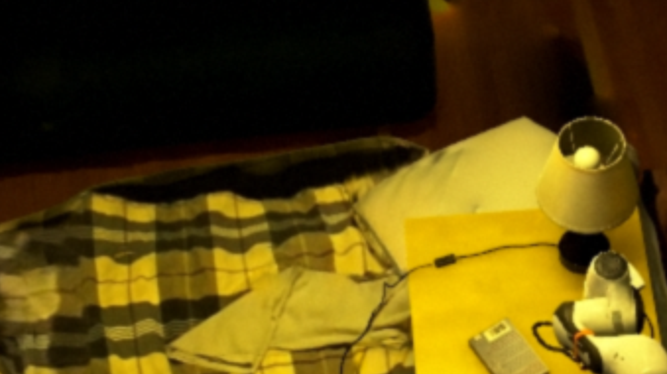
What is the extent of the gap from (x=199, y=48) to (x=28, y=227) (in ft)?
2.70

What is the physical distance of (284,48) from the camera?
223.62 inches

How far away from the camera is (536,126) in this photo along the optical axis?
5189mm

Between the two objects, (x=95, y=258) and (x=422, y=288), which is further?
(x=95, y=258)

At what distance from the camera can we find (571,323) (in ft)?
12.76

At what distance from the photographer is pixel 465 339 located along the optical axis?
4.38 metres

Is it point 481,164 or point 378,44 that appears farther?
point 378,44

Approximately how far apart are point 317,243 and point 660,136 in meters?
1.51

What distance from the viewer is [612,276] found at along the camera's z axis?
390.8 centimetres

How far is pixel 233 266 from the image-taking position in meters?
5.04

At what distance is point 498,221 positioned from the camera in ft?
15.04

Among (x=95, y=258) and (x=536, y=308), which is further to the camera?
(x=95, y=258)

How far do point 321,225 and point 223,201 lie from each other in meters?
0.28

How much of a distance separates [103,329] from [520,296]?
1.12 m

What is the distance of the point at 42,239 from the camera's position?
5.14 meters

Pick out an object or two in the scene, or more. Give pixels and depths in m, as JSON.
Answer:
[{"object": "table lamp", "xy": [569, 207], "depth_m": 4.218}, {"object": "book", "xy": [512, 373], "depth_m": 4.281}]

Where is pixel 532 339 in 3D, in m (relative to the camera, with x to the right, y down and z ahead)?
(0.444, 0.341, 4.366)

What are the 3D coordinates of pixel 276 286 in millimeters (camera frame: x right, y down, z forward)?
(-146, 253, 4995)
